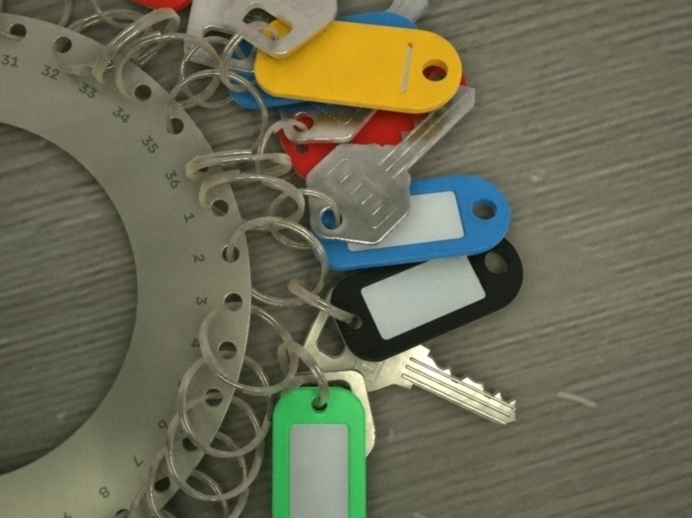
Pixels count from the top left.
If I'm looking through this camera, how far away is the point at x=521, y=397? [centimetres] approx. 18.7 cm
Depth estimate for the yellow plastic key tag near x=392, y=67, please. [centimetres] approx. 17.7 cm
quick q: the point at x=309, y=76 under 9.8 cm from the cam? no
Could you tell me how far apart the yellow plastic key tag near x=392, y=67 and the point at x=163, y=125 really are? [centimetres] approx. 5.7 cm
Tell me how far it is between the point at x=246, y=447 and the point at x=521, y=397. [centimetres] approx. 6.9 cm
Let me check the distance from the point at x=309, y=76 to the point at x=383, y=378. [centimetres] approx. 7.5 cm
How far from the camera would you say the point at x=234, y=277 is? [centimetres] approx. 17.8 cm
